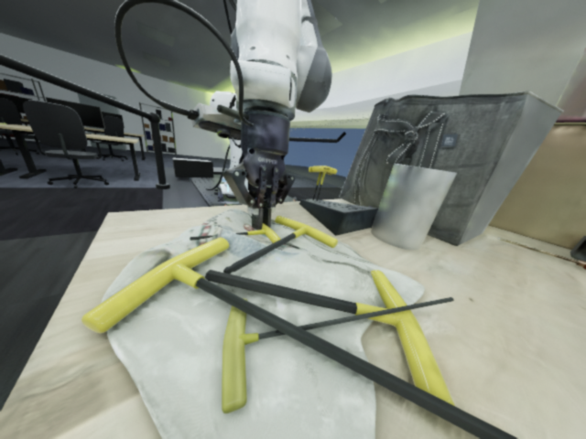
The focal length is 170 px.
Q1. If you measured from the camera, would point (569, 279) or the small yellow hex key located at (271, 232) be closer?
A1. the small yellow hex key located at (271, 232)

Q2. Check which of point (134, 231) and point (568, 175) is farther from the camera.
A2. point (568, 175)

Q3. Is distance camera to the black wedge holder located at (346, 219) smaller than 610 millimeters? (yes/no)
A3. yes

